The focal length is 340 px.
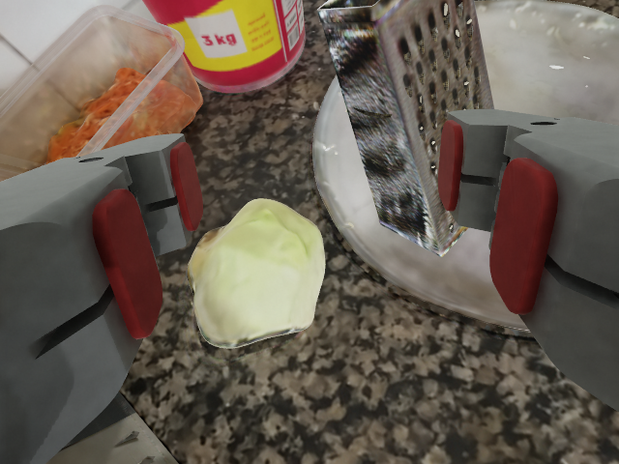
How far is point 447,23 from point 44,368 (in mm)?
210

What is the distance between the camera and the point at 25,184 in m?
0.069

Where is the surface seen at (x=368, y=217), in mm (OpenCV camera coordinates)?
(54, -13, 308)

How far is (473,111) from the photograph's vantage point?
0.436 feet

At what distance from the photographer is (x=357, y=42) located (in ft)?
0.555

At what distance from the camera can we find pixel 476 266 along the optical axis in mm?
280

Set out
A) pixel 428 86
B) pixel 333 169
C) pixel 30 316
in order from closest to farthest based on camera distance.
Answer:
pixel 30 316 → pixel 428 86 → pixel 333 169

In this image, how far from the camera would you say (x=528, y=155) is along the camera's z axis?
68 millimetres

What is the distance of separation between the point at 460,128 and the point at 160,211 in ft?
0.340

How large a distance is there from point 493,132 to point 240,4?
284 mm

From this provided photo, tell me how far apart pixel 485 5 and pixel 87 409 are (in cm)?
47.2

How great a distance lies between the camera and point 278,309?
22.1cm

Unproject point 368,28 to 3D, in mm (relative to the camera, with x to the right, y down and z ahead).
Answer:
(28, -96, 158)

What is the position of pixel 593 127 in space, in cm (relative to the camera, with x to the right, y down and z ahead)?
(6.6, -2.4, 7.7)

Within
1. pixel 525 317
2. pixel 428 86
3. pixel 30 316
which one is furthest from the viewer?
pixel 428 86

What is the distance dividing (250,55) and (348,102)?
18.8 cm

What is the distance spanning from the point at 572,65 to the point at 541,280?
394mm

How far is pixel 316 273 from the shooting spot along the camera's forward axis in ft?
0.802

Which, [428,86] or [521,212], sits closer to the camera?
[521,212]

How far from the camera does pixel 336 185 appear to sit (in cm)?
32.0

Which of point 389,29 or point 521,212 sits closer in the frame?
point 521,212

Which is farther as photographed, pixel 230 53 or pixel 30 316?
pixel 230 53

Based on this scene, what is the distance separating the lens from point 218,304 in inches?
8.86
